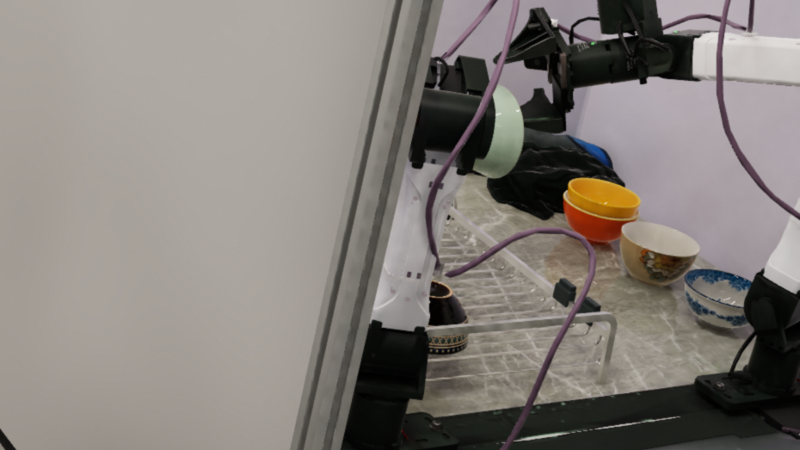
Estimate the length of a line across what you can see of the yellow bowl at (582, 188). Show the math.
Physical size: about 10.7 cm
Opposite edges: (567, 189), (638, 207)
Size in pixels = sqrt((638 - 567)^2 + (207 - 189)^2) = 73 px
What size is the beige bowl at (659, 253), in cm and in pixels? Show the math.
Physical size: about 10.5 cm
Opposite edges: (620, 243), (690, 266)
Size in pixels = sqrt((690 - 620)^2 + (266 - 243)^2) = 74 px
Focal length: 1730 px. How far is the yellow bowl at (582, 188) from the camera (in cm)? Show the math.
Distance = focal length * physical size / size in pixels = 1730 * 10.7 / 73 = 253.6 cm
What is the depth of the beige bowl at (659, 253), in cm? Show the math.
Distance = focal length * physical size / size in pixels = 1730 * 10.5 / 74 = 245.5 cm
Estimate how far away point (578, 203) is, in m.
2.561
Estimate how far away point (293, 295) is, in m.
1.424
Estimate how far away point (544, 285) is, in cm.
224.0
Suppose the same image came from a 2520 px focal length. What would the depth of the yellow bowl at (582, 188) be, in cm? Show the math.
Distance = focal length * physical size / size in pixels = 2520 * 10.7 / 73 = 369.4 cm
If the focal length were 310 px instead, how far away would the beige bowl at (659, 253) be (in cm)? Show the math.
Distance = focal length * physical size / size in pixels = 310 * 10.5 / 74 = 44.0 cm
